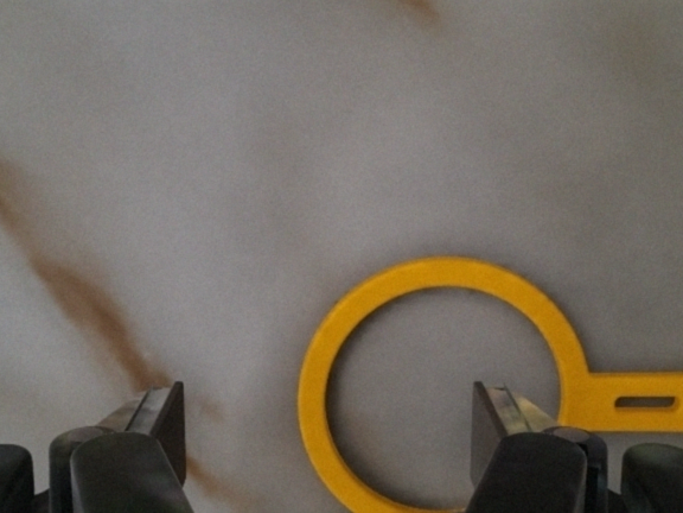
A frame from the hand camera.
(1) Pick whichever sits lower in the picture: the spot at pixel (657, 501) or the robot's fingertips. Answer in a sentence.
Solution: In the picture, the spot at pixel (657, 501) appears lower than the robot's fingertips.
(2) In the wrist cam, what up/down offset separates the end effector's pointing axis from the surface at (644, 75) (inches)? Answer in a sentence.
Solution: You need 2.6 in up.
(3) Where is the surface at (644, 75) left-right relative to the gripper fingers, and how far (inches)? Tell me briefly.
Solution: 2.5 in to the right or so.
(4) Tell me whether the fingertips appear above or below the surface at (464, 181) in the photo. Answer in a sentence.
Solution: The fingertips appear below the surface at (464, 181) in the photo.
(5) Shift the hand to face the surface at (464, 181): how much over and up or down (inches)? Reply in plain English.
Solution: 1.1 in to the right and 1.8 in up to line up with the surface at (464, 181).
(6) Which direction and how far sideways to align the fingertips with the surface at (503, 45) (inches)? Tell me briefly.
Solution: Roughly 1.4 in to the right for the surface at (503, 45).
